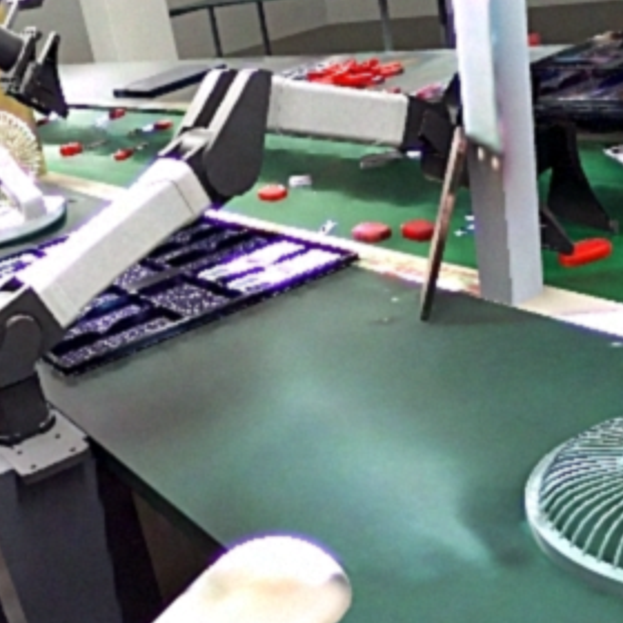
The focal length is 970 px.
Tell me how much more distant the spot at (183, 234) is than the grey post at (517, 239). Round it.
0.5m

Tell me how much more distant the black grid tray at (163, 294) is than the spot at (372, 610). Round it.
0.6m

Tell me how much more distant the spot at (610, 56) is than the spot at (399, 277). Round it.
0.6m

Tell me how much more distant the spot at (601, 74) is than the spot at (85, 483). Round it.
0.7m

Check whether the distance from the camera to the spot at (343, 176) is below 4m.
yes

